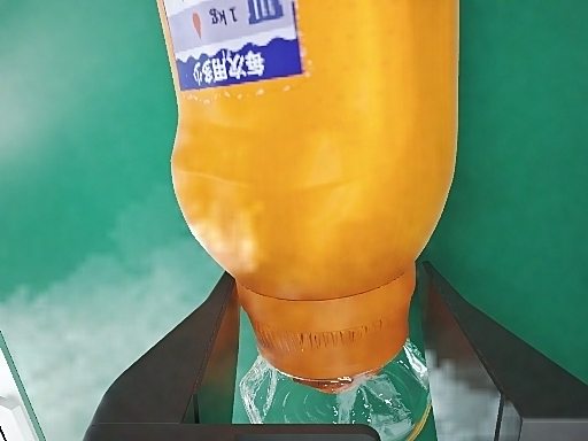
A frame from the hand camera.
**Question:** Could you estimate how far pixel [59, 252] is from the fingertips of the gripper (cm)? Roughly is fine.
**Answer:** 27 cm

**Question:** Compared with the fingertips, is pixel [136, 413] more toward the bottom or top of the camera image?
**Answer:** bottom

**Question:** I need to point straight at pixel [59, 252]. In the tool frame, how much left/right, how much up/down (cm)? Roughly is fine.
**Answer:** left: 17 cm and down: 8 cm

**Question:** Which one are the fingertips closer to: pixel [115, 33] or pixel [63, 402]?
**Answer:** pixel [115, 33]

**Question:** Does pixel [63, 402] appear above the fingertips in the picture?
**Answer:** no

